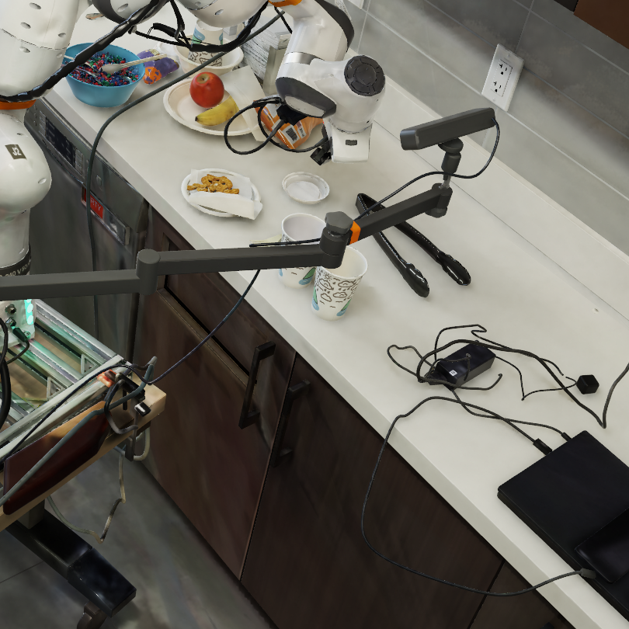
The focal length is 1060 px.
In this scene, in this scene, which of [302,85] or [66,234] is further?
[66,234]

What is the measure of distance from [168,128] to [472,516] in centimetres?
105.7

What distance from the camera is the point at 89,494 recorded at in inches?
99.87

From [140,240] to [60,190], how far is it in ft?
1.023

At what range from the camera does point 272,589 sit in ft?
7.286

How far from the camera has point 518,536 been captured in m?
1.564

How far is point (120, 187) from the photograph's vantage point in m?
2.129

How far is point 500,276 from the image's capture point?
80.04 inches

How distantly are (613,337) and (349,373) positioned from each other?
1.786 ft

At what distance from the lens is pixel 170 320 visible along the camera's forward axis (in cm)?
218.3

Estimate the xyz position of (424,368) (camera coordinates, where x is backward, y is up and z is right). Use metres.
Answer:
(-1.799, -0.092, 0.188)

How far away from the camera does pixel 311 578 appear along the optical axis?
208.1 cm

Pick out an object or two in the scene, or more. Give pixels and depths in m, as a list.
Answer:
- laptop (547, 505): 1.591 m
- white lid (314, 184): 2.128 m
- yellow banana (218, 117): 2.213 m
- blue bowl (98, 96): 2.166 m

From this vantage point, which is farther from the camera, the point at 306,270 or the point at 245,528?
the point at 245,528

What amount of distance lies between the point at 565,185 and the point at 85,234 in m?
1.033

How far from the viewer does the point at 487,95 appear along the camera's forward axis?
2.115 m

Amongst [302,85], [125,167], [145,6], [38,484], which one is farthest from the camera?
[125,167]

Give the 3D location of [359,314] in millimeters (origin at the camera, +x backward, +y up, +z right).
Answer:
(-1871, -1, 79)
